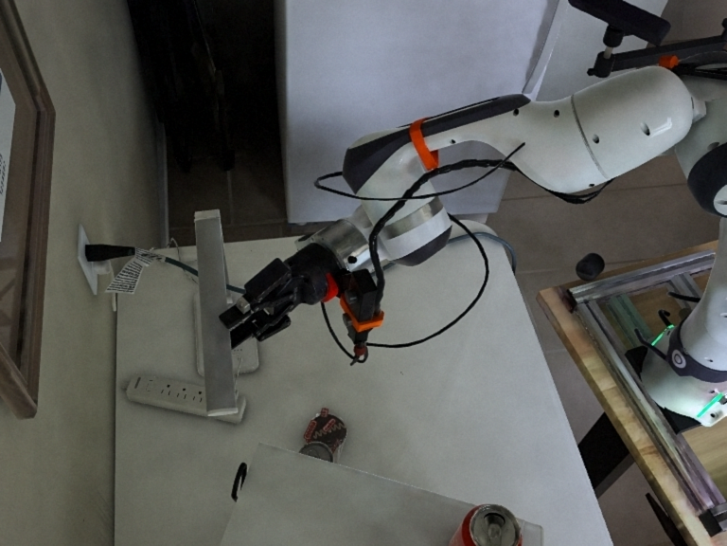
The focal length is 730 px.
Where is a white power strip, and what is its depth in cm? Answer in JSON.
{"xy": [177, 398], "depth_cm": 126.0}
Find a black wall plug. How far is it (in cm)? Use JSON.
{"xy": [101, 253], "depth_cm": 118.2}
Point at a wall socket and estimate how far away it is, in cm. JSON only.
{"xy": [88, 274], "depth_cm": 118.5}
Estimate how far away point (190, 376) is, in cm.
132.0
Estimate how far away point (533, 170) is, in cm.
85.5
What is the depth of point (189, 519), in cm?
117.2
